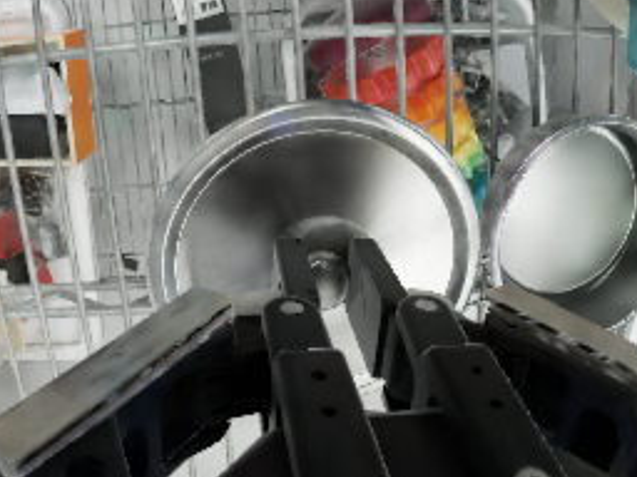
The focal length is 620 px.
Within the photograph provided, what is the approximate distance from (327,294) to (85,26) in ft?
0.452

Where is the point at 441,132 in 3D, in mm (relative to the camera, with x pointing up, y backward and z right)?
(104, -605, 125)

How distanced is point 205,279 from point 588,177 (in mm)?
180

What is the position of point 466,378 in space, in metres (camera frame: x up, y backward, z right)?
(-0.023, -0.098, 0.025)

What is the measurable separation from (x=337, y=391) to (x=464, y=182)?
0.309 feet

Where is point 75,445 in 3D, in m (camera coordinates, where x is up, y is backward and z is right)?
(-0.031, -0.081, -0.034)

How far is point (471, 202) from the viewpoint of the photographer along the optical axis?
172 mm

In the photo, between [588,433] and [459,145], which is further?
[459,145]

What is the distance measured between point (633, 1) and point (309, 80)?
527 mm

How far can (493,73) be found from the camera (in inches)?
9.38

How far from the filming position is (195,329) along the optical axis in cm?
10.6

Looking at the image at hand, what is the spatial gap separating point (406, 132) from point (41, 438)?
4.69 inches

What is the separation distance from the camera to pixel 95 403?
3.30 inches

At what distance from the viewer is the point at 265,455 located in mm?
87

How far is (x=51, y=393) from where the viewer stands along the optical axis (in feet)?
0.275

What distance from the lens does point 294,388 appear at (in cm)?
9.2

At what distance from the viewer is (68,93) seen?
1.754 feet

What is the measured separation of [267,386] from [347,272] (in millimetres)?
52

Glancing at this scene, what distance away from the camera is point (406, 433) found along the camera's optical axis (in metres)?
0.095
